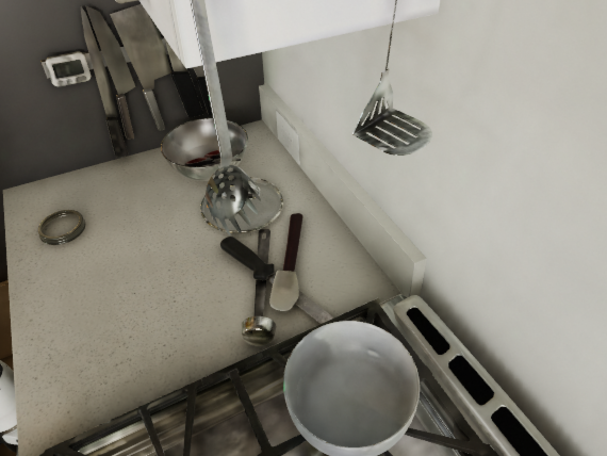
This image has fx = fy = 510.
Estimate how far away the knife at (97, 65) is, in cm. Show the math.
Real size ≈ 34.8 cm
Opposite edges: (82, 7), (122, 156)
Size in pixels = sqrt((122 - 82)^2 + (156 - 7)^2) = 154 px
Distance = focal length * real size / size in pixels = 510 * 34.8 / 154 = 115.2 cm
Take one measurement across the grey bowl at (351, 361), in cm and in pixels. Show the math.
Real size ≈ 18.0 cm
Opposite edges: (283, 390), (419, 390)
Size in pixels = 419 - 283 = 136 px
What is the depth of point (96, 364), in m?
0.815
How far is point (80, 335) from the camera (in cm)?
85.8
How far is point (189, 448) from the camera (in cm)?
67.2
